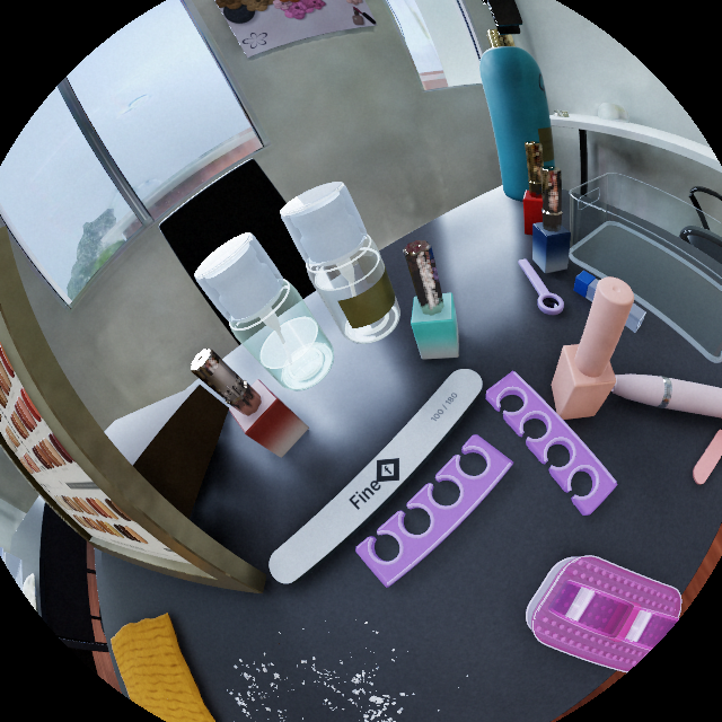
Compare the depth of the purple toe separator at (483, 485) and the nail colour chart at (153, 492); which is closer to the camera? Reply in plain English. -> The nail colour chart is closer to the camera.
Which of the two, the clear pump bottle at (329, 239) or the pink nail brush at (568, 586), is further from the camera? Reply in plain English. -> The farther one is the clear pump bottle.
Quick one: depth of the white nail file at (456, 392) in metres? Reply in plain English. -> Estimated at 0.163 metres.
